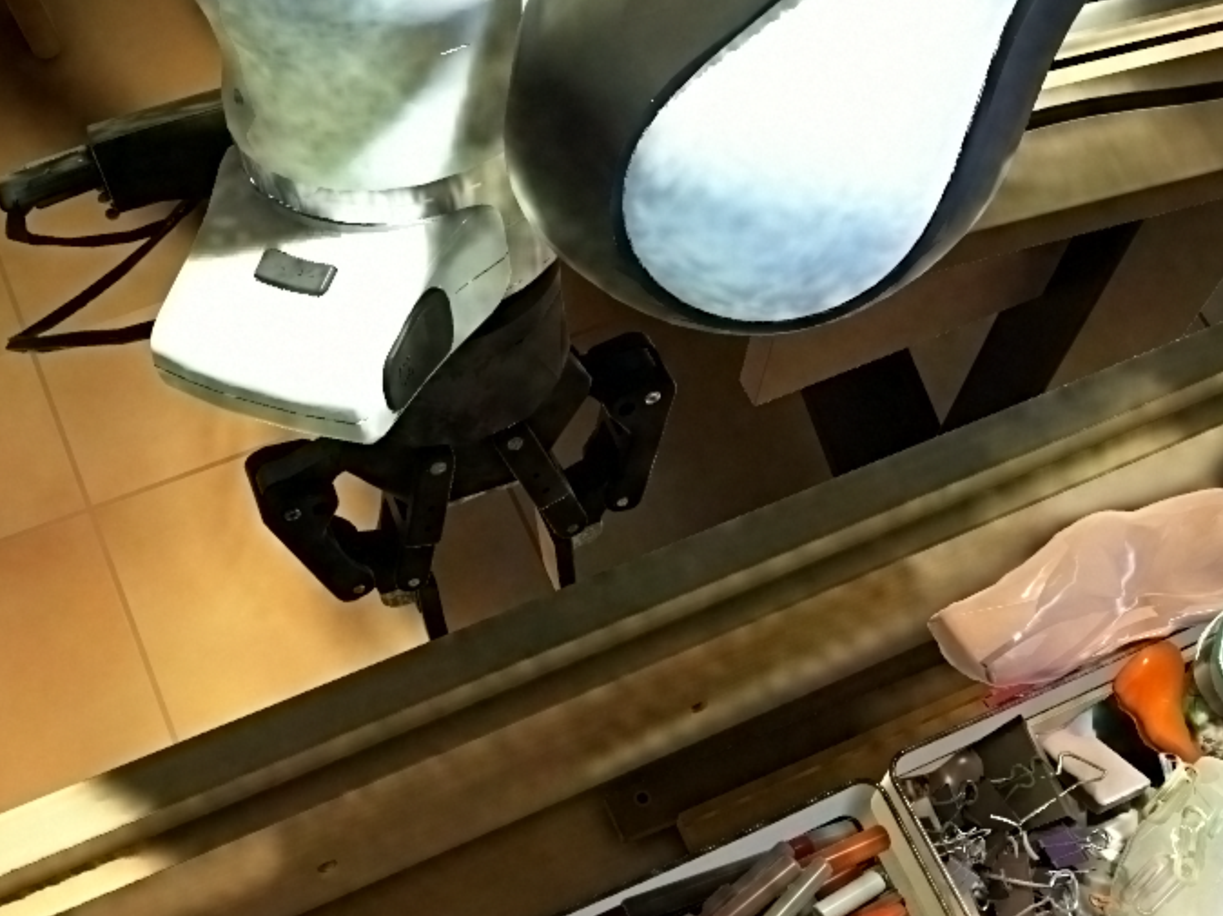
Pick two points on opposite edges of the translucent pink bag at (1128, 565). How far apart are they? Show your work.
True size ≈ 5.7 cm
Opposite edges: (1110, 509), (1153, 638)
Size in the image = √((1153 - 1110)² + (638 - 509)²) = 136 px
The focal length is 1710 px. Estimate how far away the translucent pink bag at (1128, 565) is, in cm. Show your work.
Depth = focal length × true size / size in the image = 1710 × 5.7 / 136 = 71.7 cm
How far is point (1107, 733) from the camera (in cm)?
73.9
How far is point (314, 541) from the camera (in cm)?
54.2
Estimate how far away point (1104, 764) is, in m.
0.720
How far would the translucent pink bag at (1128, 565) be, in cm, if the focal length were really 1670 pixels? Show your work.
Depth = focal length × true size / size in the image = 1670 × 5.7 / 136 = 70.0 cm
